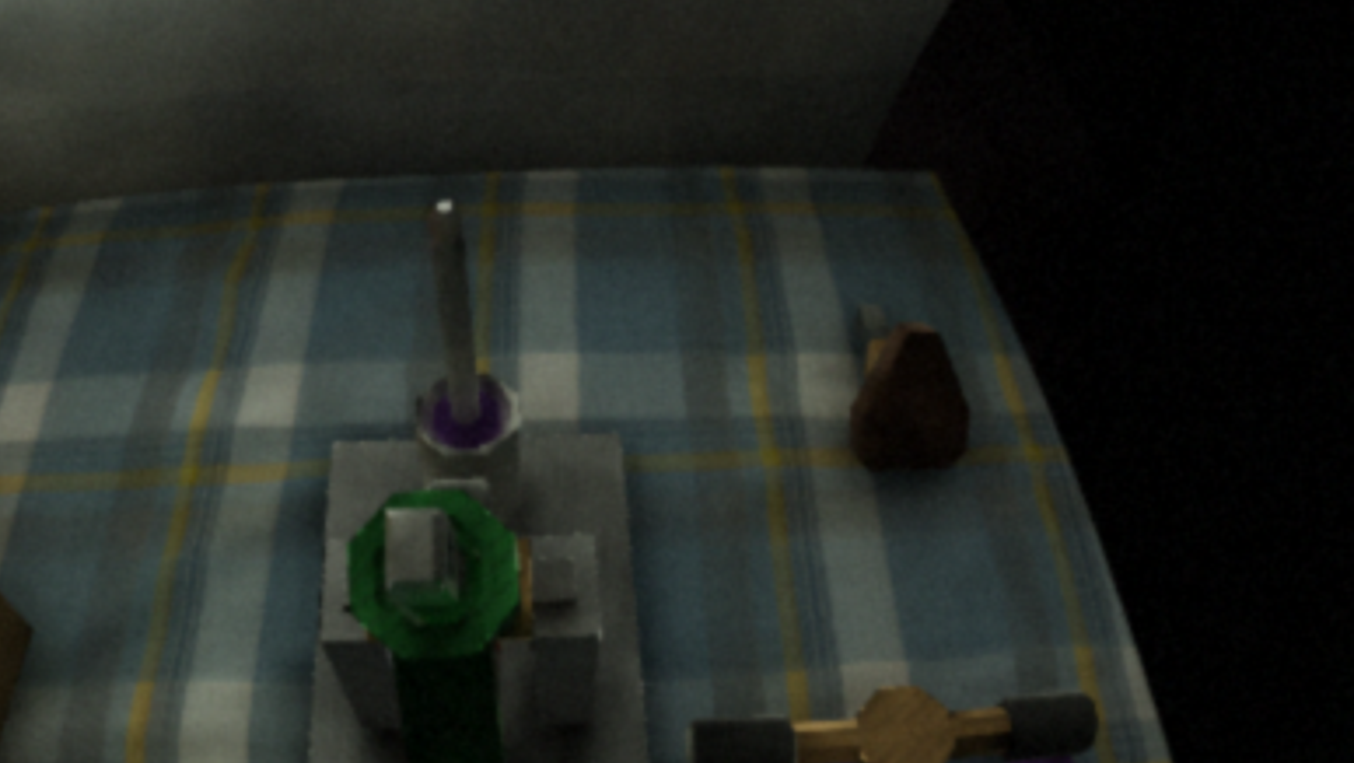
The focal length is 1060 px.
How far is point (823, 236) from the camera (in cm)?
37.7
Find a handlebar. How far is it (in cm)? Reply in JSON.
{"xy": [862, 757], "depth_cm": 21.4}
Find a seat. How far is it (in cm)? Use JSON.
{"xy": [907, 411], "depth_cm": 30.4}
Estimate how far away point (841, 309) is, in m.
0.357
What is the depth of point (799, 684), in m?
0.278
